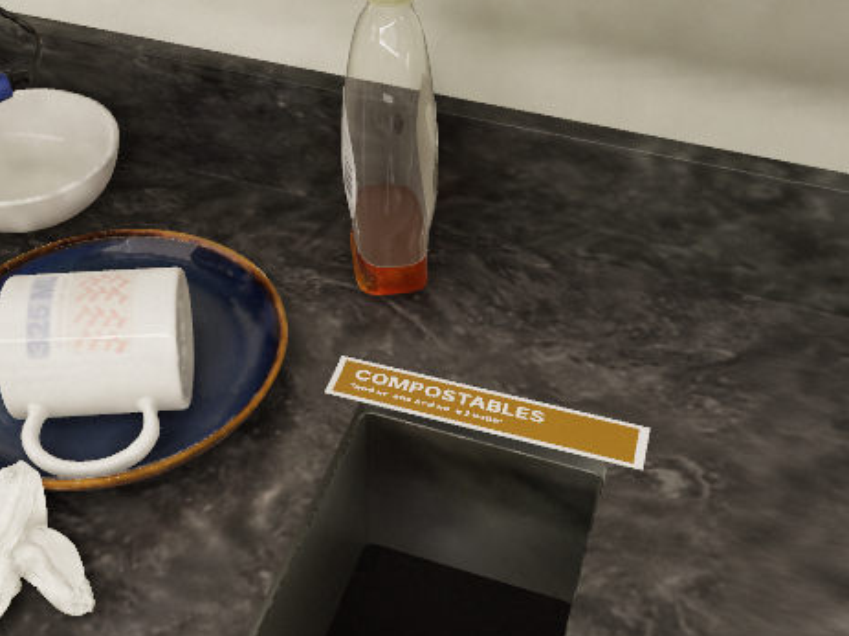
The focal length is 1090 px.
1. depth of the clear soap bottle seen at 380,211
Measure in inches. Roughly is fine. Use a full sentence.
The clear soap bottle seen at 380,211 has a depth from the camera of 26 inches.
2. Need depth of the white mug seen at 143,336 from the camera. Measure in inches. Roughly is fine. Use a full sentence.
The depth of the white mug seen at 143,336 is 23 inches.
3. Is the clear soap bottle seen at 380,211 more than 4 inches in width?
Nope
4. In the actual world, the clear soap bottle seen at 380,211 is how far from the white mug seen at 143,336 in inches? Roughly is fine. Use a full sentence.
The real-world distance between the clear soap bottle seen at 380,211 and the white mug seen at 143,336 is approximately 6 inches.
